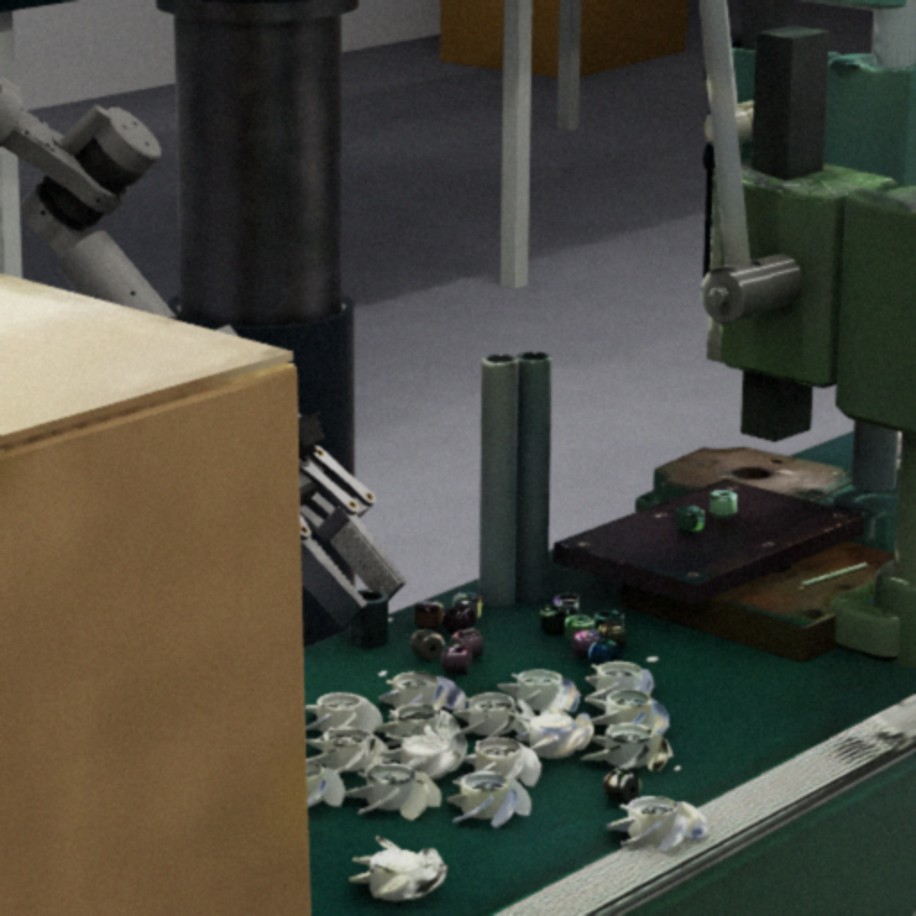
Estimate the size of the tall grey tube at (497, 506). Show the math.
Actual size ≈ 17.2 cm
Opposite edges: (496, 607), (500, 354)
Size in pixels = √((500 - 496)² + (607 - 354)²) = 253 px
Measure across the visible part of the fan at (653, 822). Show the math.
Actual size ≈ 4.7 cm
Opposite edges: (624, 818), (706, 832)
Size in pixels = √((706 - 624)² + (832 - 818)²) = 83 px
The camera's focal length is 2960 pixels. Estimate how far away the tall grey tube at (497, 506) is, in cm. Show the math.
Depth = focal length × actual size / size in pixels = 2960 × 17.2 / 253 = 201.2 cm
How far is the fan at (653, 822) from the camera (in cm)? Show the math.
Depth = focal length × actual size / size in pixels = 2960 × 4.7 / 83 = 167.6 cm
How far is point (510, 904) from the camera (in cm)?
156.1
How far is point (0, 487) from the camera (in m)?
1.18
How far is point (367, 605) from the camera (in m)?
1.90
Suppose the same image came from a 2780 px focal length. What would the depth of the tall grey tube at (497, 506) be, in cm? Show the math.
Depth = focal length × actual size / size in pixels = 2780 × 17.2 / 253 = 189.0 cm
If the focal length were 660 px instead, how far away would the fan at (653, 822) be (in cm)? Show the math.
Depth = focal length × actual size / size in pixels = 660 × 4.7 / 83 = 37.4 cm
